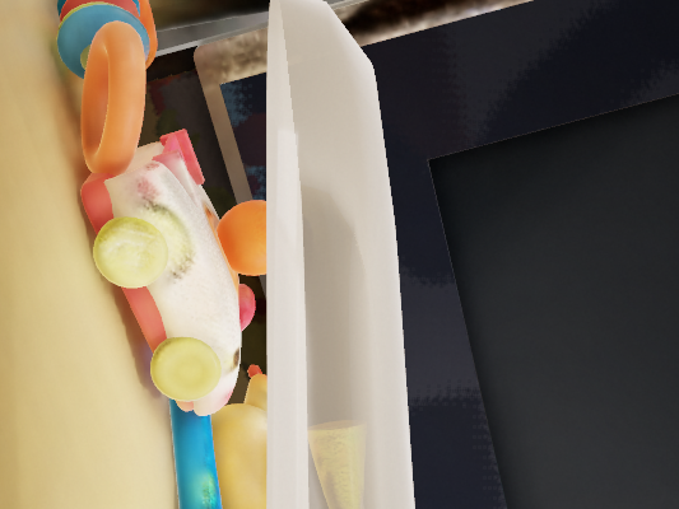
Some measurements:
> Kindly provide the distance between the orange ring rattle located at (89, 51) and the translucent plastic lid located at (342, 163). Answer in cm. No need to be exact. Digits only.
25
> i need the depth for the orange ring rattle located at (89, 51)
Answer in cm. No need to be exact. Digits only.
32
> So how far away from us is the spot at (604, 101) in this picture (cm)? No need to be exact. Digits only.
42
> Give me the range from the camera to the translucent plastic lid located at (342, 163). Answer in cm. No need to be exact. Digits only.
9
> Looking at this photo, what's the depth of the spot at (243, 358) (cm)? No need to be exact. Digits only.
46
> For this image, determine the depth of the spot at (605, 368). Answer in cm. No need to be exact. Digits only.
47
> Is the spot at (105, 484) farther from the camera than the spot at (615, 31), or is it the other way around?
spot at (615, 31)
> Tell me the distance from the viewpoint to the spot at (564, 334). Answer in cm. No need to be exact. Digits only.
46
